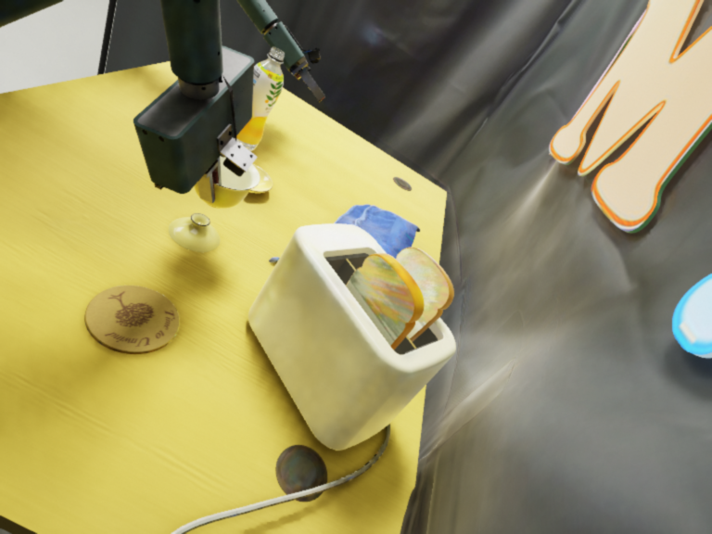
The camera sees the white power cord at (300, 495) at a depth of 17 inches.
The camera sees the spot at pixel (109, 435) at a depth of 16 inches.
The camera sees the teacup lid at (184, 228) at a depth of 25 inches.
